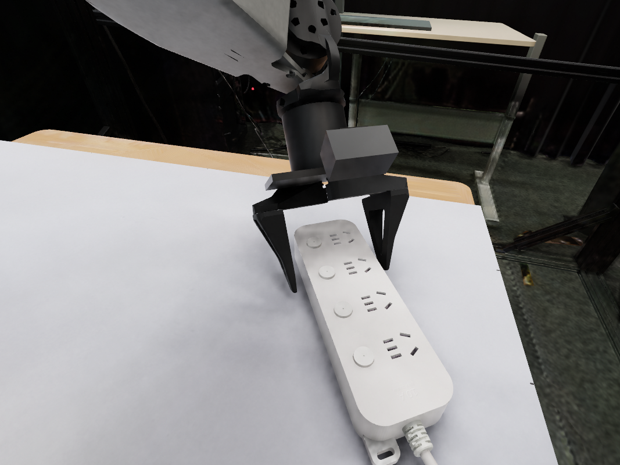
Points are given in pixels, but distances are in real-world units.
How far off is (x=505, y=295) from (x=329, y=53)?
0.273 metres

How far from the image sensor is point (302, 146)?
26.8 centimetres

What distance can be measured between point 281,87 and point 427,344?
0.244 meters

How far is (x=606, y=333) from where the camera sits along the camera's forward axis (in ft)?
3.184

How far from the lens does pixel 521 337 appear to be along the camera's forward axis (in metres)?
0.972

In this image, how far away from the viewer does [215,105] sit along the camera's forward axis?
158.5cm

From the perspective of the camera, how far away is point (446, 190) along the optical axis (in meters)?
0.484

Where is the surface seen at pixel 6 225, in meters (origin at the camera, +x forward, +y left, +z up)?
(0.392, 0.343, 0.008)

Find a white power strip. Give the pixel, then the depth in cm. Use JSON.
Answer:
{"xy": [343, 278], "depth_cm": 27.9}

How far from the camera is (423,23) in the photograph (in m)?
1.229

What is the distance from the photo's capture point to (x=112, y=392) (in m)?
0.240

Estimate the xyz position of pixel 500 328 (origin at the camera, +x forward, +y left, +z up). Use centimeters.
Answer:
(27.1, -17.0, -8.5)

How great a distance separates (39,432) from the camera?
22.2cm

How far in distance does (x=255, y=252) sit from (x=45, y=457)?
211 millimetres

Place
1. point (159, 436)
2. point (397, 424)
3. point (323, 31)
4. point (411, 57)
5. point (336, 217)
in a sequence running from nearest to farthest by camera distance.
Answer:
point (397, 424) → point (159, 436) → point (323, 31) → point (336, 217) → point (411, 57)

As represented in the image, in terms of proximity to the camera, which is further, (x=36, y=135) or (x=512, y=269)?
(x=512, y=269)

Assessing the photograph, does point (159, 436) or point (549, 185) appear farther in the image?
point (549, 185)

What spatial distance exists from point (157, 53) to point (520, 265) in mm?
1820
